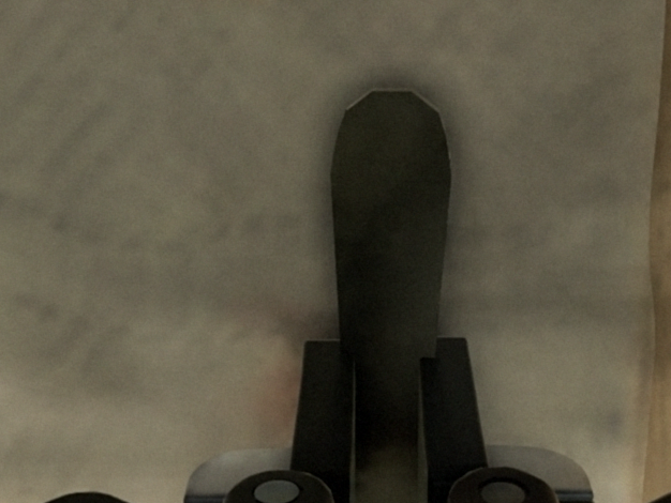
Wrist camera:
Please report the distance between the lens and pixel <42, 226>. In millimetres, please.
185mm
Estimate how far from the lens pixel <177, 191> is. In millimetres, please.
183mm
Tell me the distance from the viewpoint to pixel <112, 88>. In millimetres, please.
176mm
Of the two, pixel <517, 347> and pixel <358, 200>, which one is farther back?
pixel <517, 347>
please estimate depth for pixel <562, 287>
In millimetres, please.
188mm
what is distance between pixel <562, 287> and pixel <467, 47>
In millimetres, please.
41mm
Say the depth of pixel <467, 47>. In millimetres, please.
172mm
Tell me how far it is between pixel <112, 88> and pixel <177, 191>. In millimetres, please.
18mm
